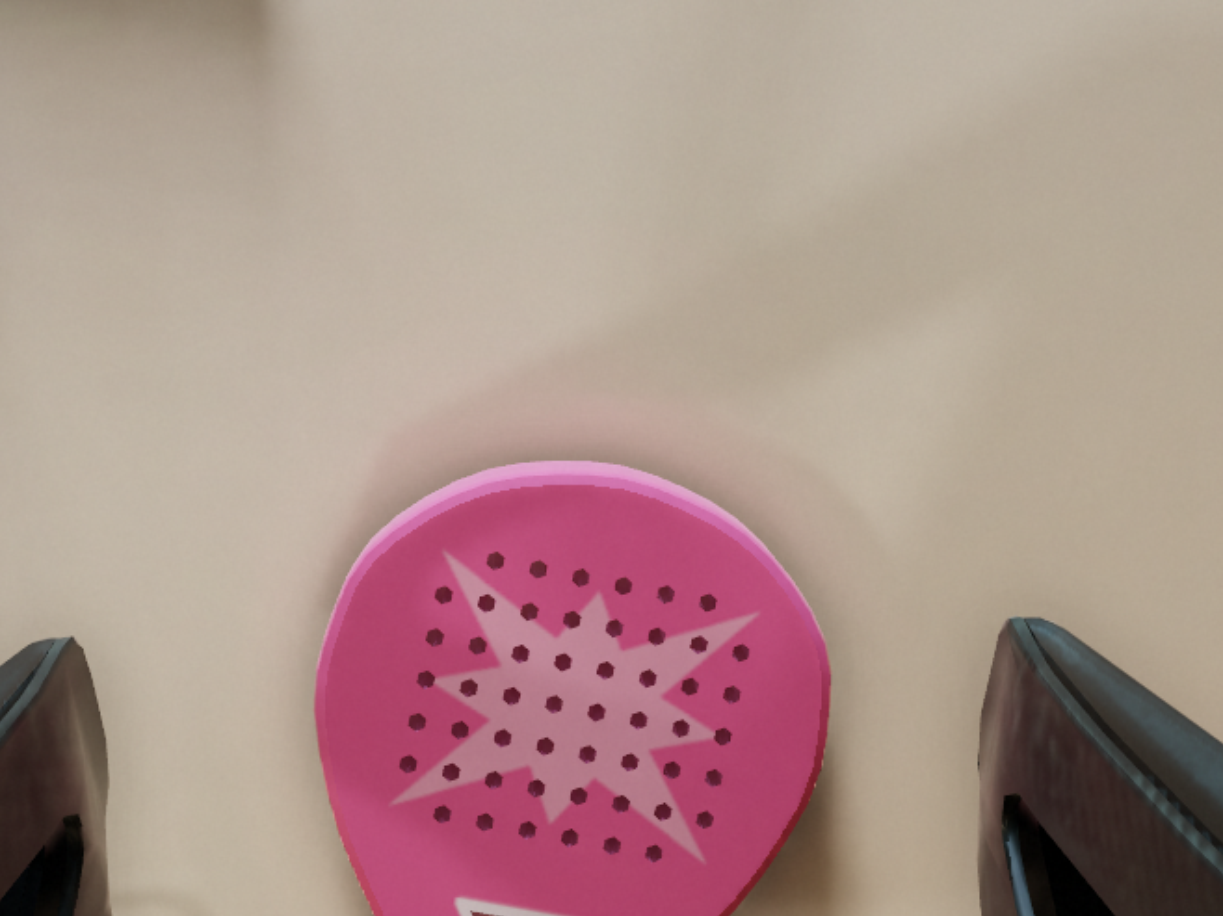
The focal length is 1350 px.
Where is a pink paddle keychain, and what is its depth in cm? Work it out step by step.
Position in the image: (558, 615)
Edge pixels: (317, 740), (826, 740)
Size in the image = 826 - 317 = 509 px
Real size: about 4.2 cm
Distance = focal length * real size / size in the image = 1350 * 4.2 / 509 = 11.1 cm
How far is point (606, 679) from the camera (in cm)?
11.2
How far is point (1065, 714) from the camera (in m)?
0.084
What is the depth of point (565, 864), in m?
0.112
